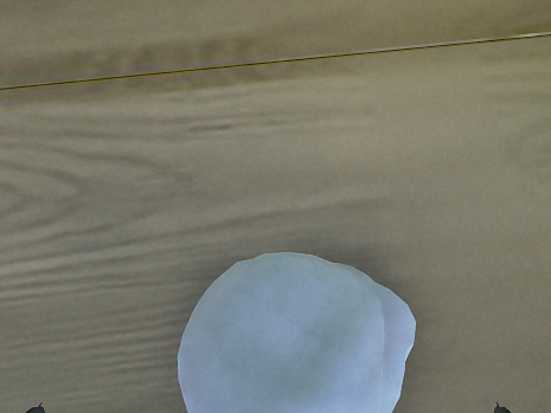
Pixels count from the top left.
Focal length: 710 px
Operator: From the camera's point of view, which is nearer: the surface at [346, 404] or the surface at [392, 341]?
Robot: surface at [346, 404]
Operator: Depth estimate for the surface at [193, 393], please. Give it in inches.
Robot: 8.1
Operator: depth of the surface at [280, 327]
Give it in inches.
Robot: 8.0
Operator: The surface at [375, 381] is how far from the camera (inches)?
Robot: 7.9
